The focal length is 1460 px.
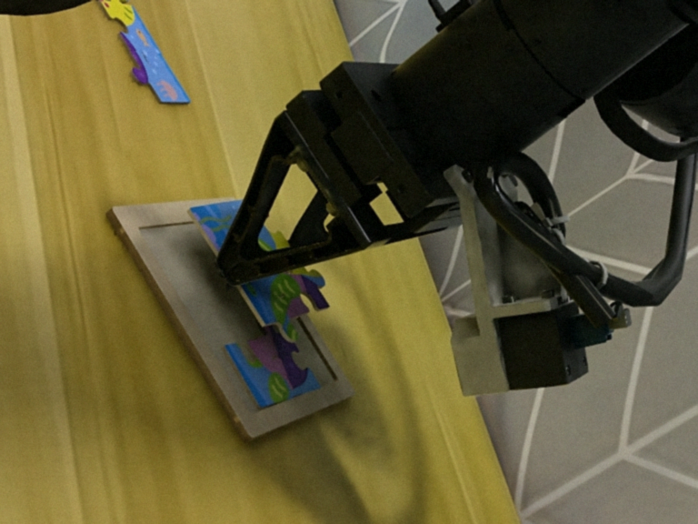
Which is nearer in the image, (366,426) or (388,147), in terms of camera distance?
(388,147)

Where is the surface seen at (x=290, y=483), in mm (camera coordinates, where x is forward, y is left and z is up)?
(584, 23, -89)

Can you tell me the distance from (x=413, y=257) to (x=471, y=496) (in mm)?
175

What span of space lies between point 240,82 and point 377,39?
0.199m

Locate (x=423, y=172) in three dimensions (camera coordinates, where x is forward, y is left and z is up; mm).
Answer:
(547, -28, 34)

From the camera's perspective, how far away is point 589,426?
29.62 inches

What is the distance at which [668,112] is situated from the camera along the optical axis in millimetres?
593

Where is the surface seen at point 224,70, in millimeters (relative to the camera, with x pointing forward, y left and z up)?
(780, 66, 102)

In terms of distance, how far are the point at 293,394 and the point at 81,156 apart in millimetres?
133

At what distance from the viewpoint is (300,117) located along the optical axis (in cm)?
55.6

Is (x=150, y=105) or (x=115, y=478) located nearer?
(x=115, y=478)

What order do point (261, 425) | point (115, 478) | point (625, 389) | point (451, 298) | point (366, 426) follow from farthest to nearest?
point (451, 298)
point (625, 389)
point (366, 426)
point (261, 425)
point (115, 478)

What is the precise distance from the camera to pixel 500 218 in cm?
53.9

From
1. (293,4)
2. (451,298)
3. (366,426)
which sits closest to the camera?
(366,426)

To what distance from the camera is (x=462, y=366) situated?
0.576 m

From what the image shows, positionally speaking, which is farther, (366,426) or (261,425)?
(366,426)

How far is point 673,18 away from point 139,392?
9.36 inches

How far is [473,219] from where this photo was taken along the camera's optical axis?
559mm

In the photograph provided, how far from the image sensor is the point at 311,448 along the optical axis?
0.615 m

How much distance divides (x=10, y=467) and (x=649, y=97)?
0.288m

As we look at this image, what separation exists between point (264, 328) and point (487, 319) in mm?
112

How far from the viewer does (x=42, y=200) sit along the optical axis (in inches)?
21.94

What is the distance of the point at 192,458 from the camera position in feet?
1.763
